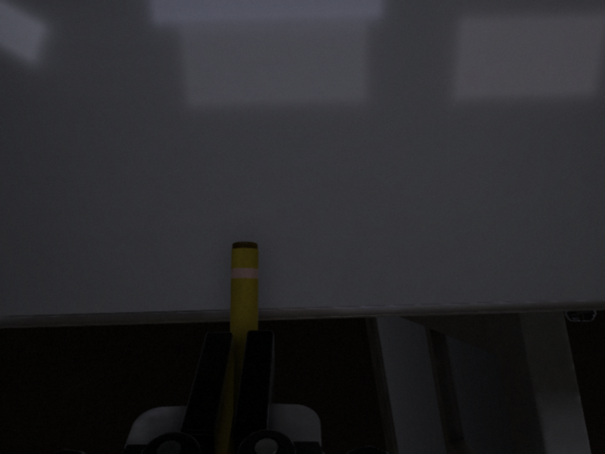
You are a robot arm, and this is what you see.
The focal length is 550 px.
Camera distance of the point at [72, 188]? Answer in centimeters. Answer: Around 20.4 centimeters.
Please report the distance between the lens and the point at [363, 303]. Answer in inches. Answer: Around 7.9 inches.
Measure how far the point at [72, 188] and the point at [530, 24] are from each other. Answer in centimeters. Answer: Around 18.4 centimeters.
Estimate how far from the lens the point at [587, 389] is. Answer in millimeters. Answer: Around 1246 millimeters.
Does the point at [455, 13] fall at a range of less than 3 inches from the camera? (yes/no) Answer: No.
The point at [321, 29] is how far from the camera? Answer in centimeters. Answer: Around 21.0 centimeters.
